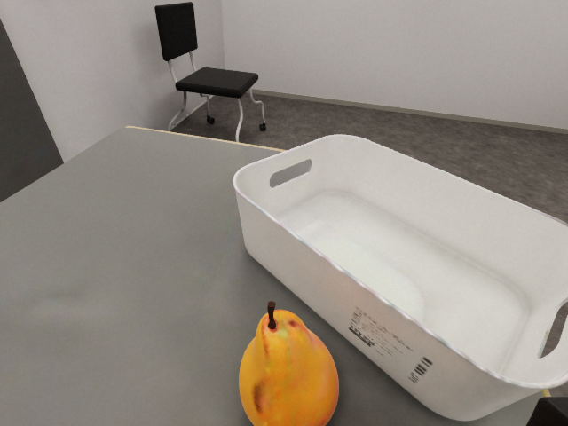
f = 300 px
The orange pear @ column 291, row 383 and the office chair @ column 206, row 82: which is further from the camera?
The office chair
The white plastic basket @ column 369, row 269 and point column 50, row 23: which is further from the camera?
Point column 50, row 23
Point column 34, row 175 and point column 496, row 290: which is further from the camera?
Point column 34, row 175
Point column 404, row 252 and point column 103, row 35: which is further from the camera?
Point column 103, row 35
Point column 97, row 205 and point column 351, row 360: which is further from the camera?
Point column 97, row 205
How far is the office chair @ column 206, row 82 to the orange pear @ column 291, row 383?
195.2 centimetres
